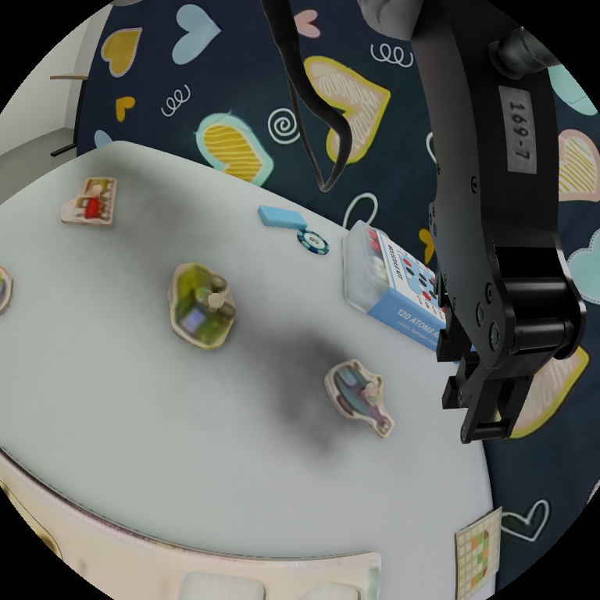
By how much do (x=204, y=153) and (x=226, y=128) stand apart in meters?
0.050

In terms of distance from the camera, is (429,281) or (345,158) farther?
(429,281)

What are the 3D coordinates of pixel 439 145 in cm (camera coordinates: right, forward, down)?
(4.7, 6.1, -5.2)

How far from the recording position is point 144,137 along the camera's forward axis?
26.0 centimetres

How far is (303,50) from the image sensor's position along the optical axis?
0.184 meters

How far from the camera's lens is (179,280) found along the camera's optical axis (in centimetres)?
14.5

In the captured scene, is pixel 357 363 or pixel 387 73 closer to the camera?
pixel 357 363

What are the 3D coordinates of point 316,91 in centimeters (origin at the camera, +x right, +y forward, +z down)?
(2.1, 22.4, -26.1)

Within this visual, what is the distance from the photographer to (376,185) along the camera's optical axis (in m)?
0.309

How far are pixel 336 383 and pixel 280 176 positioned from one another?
0.926ft

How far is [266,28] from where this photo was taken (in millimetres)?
160

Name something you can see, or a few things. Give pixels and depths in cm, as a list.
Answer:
- clear plastic kit box (352,287): 22.2 cm
- blue rectangular block (273,215): 24.9 cm
- poker chip (314,244): 26.1 cm

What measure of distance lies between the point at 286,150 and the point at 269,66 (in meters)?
0.123

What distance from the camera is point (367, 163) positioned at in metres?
0.288

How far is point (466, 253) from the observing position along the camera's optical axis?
0.057m

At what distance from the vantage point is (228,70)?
0.202 metres

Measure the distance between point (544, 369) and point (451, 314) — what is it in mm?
187

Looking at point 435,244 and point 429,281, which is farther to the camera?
point 429,281
